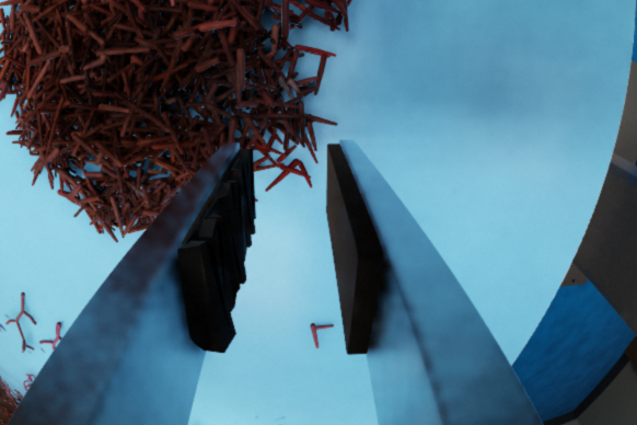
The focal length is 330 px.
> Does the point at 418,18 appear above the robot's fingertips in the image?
Yes.
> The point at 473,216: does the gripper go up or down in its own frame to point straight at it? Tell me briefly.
Move down.
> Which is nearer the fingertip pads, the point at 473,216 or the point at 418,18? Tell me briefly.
Go with the point at 418,18.
